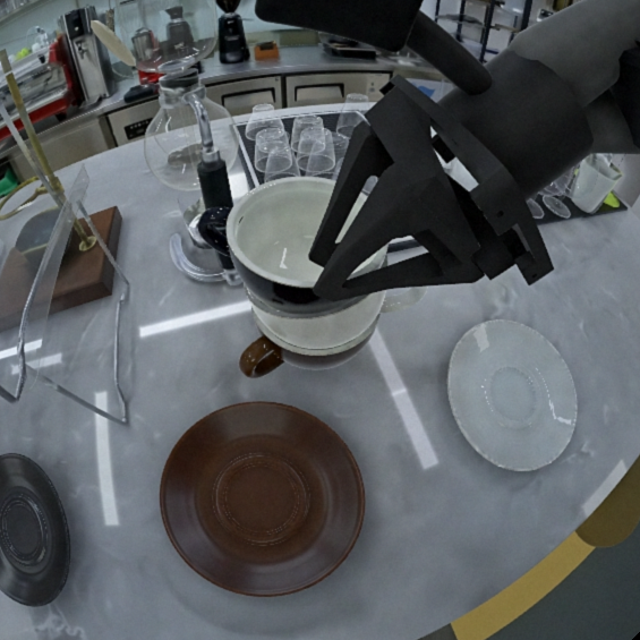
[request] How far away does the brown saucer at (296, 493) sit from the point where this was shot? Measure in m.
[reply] 0.219 m
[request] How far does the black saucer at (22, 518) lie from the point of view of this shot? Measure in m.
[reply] 0.167 m
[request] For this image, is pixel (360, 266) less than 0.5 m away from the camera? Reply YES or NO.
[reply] YES
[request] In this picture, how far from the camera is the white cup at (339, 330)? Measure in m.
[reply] 0.202 m
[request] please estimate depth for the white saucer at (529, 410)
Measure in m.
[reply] 0.258 m
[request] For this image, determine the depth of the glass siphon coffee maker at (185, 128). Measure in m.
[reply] 0.231 m
